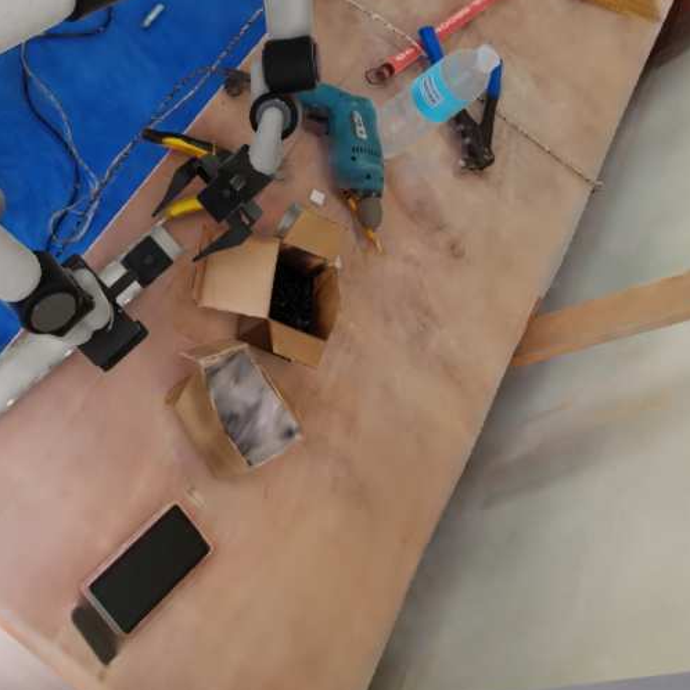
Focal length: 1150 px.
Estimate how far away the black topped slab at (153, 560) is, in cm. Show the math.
Real span ≈ 16.1 cm
Edges: (99, 615), (193, 521)
Span in the image = √((193 - 99)² + (615 - 521)²) = 133 px
Depth = focal length × real span / span in the image = 1150 × 16.1 / 133 = 139.2 cm
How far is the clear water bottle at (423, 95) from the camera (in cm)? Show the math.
Real span ≈ 7.4 cm
Edges: (413, 81), (443, 122)
Span in the image = √((443 - 413)² + (122 - 81)²) = 51 px
Depth = focal length × real span / span in the image = 1150 × 7.4 / 51 = 166.9 cm
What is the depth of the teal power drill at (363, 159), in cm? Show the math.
Real span ≈ 8.2 cm
Edges: (331, 173), (382, 151)
Span in the image = √((382 - 331)² + (173 - 151)²) = 56 px
Depth = focal length × real span / span in the image = 1150 × 8.2 / 56 = 168.4 cm
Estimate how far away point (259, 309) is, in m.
1.452
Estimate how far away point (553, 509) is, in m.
1.898
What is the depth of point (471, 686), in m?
1.793
